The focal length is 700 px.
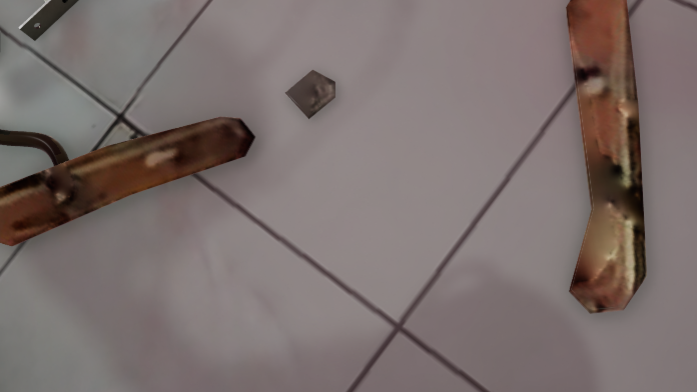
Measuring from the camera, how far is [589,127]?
0.475 metres

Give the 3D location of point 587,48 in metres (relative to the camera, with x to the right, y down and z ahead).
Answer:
(0.167, -0.103, 0.491)

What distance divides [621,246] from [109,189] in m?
0.380

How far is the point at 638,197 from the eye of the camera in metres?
0.454

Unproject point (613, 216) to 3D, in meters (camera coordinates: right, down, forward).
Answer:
(0.171, 0.013, 0.454)

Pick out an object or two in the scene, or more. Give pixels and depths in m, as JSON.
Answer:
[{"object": "brown handle plate", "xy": [108, 173], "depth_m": 0.549}, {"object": "reddish-brown metal plate", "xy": [625, 265], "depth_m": 0.444}]

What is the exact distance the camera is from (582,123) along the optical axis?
477 mm

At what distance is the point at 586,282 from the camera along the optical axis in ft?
1.464

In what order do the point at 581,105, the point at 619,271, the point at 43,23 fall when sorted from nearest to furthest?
the point at 619,271 → the point at 581,105 → the point at 43,23

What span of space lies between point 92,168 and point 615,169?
0.389 meters

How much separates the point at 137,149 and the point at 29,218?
0.358 ft

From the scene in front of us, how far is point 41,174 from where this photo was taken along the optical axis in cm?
55.5

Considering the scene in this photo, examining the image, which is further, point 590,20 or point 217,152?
point 217,152

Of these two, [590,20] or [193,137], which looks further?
[193,137]

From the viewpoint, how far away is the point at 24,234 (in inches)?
22.13

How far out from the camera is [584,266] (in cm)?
44.9

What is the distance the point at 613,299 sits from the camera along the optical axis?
0.439 metres

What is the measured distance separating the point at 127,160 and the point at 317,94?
0.521 feet
